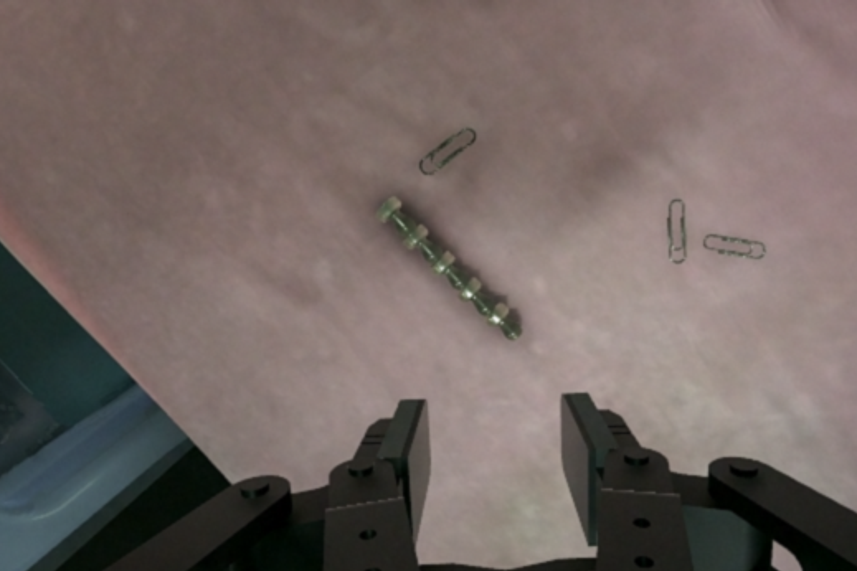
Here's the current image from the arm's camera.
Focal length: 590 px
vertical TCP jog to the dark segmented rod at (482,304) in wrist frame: Up 1.4 cm.
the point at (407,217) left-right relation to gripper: Left.
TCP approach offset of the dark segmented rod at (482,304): 10.7 cm.
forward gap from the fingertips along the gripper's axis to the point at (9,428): 25.9 cm.
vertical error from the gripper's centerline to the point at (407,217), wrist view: Up 5.2 cm.
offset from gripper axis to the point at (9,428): Left 33.9 cm, down 10.5 cm.
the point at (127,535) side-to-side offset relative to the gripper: Left 22.0 cm.
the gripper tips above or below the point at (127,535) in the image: Above.
